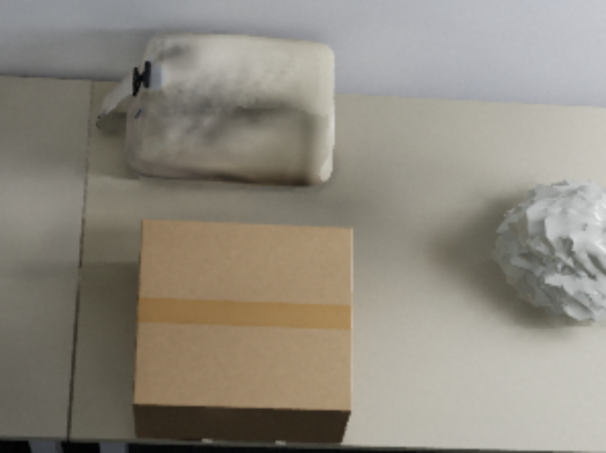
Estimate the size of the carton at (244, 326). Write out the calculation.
True size ≈ 37.2 cm
Edge pixels: (241, 440), (248, 224)
Size in the image = √((248 − 241)² + (440 − 224)²) = 216 px
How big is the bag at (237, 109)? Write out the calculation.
True size ≈ 42.8 cm
Edge pixels: (102, 103), (334, 114)
Size in the image = √((334 − 102)² + (114 − 103)²) = 232 px
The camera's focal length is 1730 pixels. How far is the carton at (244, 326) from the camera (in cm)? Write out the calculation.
Depth = focal length × true size / size in the image = 1730 × 37.2 / 216 = 297.9 cm
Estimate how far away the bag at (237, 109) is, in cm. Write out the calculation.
Depth = focal length × true size / size in the image = 1730 × 42.8 / 232 = 319.2 cm
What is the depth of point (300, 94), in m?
2.985
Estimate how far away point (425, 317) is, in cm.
315.7
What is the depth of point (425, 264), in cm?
319.1
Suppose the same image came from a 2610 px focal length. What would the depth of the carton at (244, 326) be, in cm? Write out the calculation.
Depth = focal length × true size / size in the image = 2610 × 37.2 / 216 = 449.5 cm
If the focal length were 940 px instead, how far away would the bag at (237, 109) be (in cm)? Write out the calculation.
Depth = focal length × true size / size in the image = 940 × 42.8 / 232 = 173.4 cm
